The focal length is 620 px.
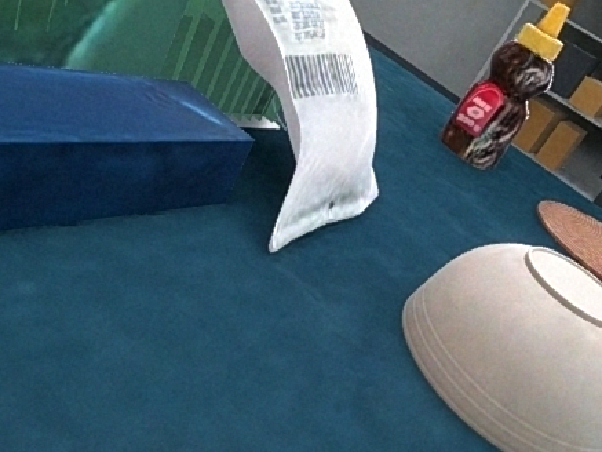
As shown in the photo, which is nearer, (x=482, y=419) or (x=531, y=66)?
(x=482, y=419)

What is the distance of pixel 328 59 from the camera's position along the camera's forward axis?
11.68 inches

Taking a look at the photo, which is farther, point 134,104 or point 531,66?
point 531,66

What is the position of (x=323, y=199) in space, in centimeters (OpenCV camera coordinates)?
(1.3, -1.4, 31.3)

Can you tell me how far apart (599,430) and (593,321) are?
44 millimetres

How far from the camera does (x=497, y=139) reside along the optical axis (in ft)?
1.837

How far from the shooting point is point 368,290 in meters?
0.303

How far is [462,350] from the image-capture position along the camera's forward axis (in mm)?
255

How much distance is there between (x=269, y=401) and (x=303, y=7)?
0.598 feet

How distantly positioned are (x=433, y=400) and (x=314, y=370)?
0.055 m

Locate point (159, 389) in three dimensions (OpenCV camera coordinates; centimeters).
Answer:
(-4.3, 5.1, 19.9)

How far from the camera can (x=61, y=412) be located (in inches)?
6.99

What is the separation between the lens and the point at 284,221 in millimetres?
291

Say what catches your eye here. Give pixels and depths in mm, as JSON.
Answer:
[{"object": "white packet", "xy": [329, 179], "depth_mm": 311}, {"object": "beige bowl", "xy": [564, 398], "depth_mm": 239}, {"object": "brown sauce bottle", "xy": [477, 134], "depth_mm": 558}]

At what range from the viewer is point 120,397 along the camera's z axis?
0.623 ft

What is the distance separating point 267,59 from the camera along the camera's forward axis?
0.965 ft

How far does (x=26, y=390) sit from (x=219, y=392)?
0.190 ft
